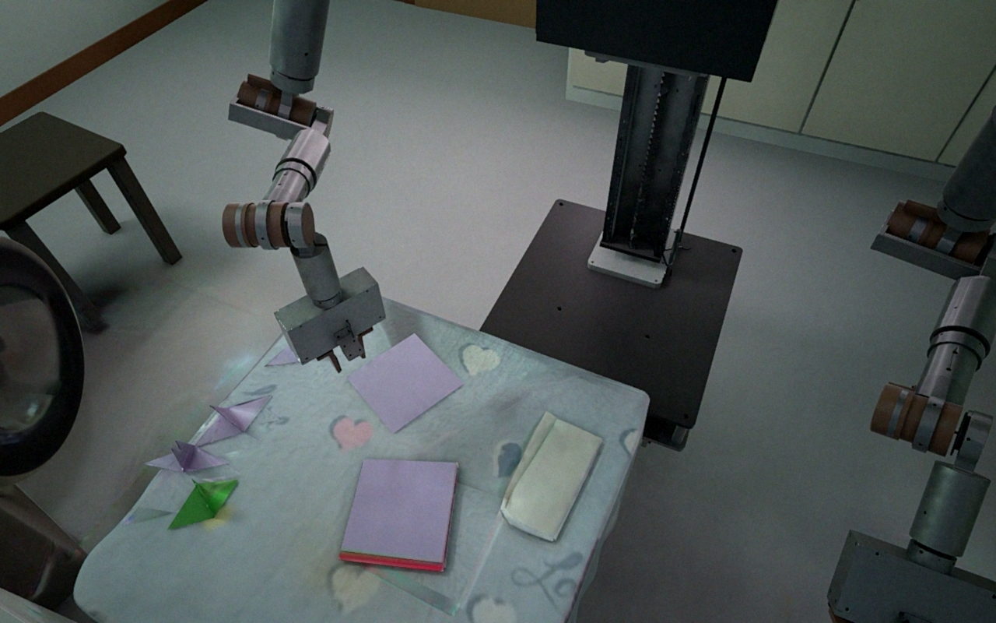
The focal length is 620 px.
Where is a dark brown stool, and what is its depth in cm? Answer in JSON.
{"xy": [44, 165], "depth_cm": 162.9}
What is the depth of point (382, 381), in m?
1.096
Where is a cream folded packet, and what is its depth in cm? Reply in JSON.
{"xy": [540, 512], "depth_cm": 92.5}
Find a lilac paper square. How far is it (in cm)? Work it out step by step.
Location: (384, 383)
Edges: (369, 405), (437, 357)
Size in the image = √((437 − 369)² + (405 − 357)²) = 83 px
Physical size ≈ 14.8 cm
Depth = focal length × physical size / size in the image = 620 × 14.8 / 83 = 110.6 cm
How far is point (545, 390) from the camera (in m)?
1.079
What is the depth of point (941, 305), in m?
1.817
